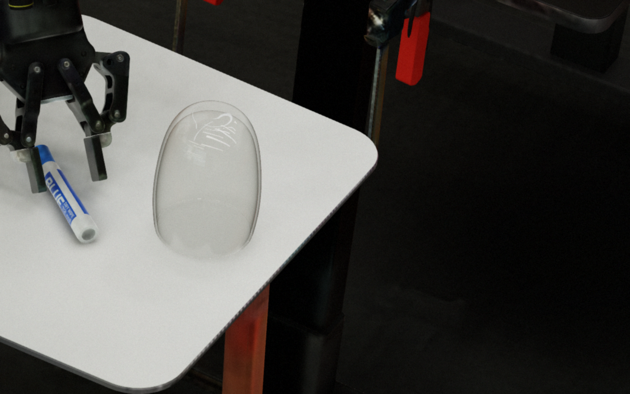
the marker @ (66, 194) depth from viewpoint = 1.93m
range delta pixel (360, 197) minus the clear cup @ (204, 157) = 1.18m
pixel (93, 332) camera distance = 1.83m
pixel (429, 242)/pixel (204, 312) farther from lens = Pixel (429, 242)
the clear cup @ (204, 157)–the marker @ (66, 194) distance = 0.14m
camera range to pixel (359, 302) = 2.86m
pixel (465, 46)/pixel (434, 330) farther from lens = Pixel (465, 46)
